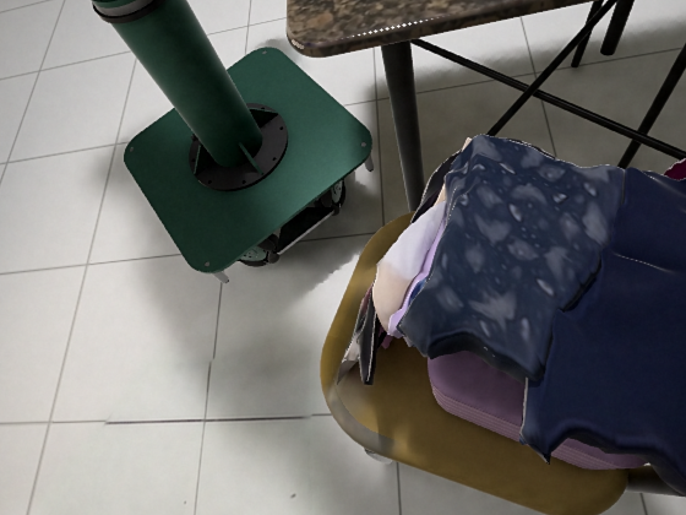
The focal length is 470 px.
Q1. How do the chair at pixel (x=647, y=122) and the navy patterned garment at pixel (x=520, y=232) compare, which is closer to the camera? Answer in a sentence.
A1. For the chair at pixel (x=647, y=122) versus the navy patterned garment at pixel (x=520, y=232), closer to the camera is the navy patterned garment.

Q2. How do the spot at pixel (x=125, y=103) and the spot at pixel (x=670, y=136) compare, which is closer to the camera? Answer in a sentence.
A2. For the spot at pixel (x=125, y=103) versus the spot at pixel (x=670, y=136), closer to the camera is the spot at pixel (x=670, y=136).

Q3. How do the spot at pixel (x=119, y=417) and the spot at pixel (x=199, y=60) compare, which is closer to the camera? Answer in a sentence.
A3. For the spot at pixel (x=119, y=417) versus the spot at pixel (x=199, y=60), closer to the camera is the spot at pixel (x=199, y=60).

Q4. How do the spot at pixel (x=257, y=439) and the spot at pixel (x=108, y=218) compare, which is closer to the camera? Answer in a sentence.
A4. For the spot at pixel (x=257, y=439) versus the spot at pixel (x=108, y=218), closer to the camera is the spot at pixel (x=257, y=439).

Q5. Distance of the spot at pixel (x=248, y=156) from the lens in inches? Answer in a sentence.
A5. The scene depth at the spot at pixel (x=248, y=156) is 40.9 inches.

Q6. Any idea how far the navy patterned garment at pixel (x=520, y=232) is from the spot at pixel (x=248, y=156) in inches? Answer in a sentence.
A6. Measured point to point, the navy patterned garment at pixel (x=520, y=232) and the spot at pixel (x=248, y=156) are 30.5 inches apart.

